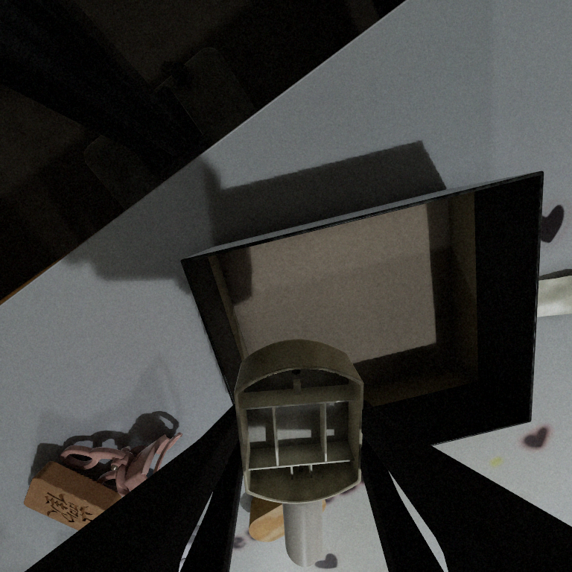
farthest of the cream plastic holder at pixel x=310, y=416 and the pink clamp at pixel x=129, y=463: The pink clamp.
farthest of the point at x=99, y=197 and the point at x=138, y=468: The point at x=99, y=197.
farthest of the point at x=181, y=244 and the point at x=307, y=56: The point at x=307, y=56.
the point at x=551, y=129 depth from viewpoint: 18.2 cm.
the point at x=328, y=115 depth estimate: 17.1 cm.
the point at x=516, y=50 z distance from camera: 16.7 cm.
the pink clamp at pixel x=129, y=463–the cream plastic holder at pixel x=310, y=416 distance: 21.4 cm.
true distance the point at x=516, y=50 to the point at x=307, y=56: 84.3 cm.
